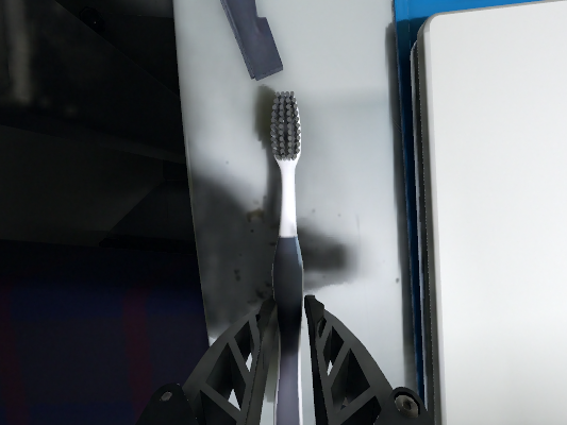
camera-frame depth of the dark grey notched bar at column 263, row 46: around 13.3 cm
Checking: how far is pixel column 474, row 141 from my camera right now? around 10.5 cm
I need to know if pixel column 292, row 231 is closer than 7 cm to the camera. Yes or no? no
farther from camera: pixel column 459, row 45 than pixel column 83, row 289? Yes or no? no
